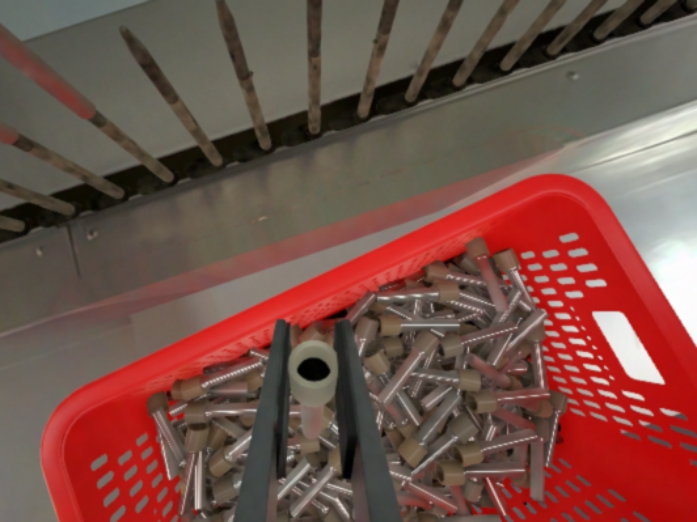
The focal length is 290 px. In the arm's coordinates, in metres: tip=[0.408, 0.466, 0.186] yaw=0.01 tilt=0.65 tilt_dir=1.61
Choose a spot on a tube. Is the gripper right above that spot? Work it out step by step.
Tube: pixel (329, 469)
Spot straight below the gripper: (313, 315)
Gap right in the picture ≈ 0.015 m
Gap up in the picture ≈ -0.154 m
Picture right, in the arm's axes = (cos(yaw), sin(yaw)) = (cos(0.01), sin(0.01)) = (1.000, 0.010)
Picture up, in the arm's axes = (-sin(yaw), cos(yaw)) = (-0.010, 1.000)
Move = gap right · picture right + gap up · picture up = 0.015 · (1.000, 0.010) + (-0.154) · (-0.010, 1.000) = (0.017, -0.154) m
Goal = tip + move = (0.408, 0.466) + (0.017, -0.154) = (0.425, 0.312) m
Length of the move = √(0.017² + (-0.154)²) = 0.155 m
Lined up (within 0.02 m)? 0.155 ≥ 0.02, so no
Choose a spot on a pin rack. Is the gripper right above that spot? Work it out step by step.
Pin rack: pixel (485, 73)
Spot straight below the gripper: (313, 315)
Gap right in the picture ≈ 0.175 m
Gap up in the picture ≈ 0.247 m
Picture right, in the arm's axes = (cos(yaw), sin(yaw)) = (cos(0.01), sin(0.01)) = (1.000, 0.010)
Picture up, in the arm's axes = (-sin(yaw), cos(yaw)) = (-0.010, 1.000)
Move = gap right · picture right + gap up · picture up = 0.175 · (1.000, 0.010) + 0.247 · (-0.010, 1.000) = (0.173, 0.249) m
Goal = tip + move = (0.408, 0.466) + (0.173, 0.249) = (0.581, 0.715) m
Length of the move = √(0.173² + 0.249²) = 0.303 m
Lined up (within 0.02 m)? 0.303 ≥ 0.02, so no
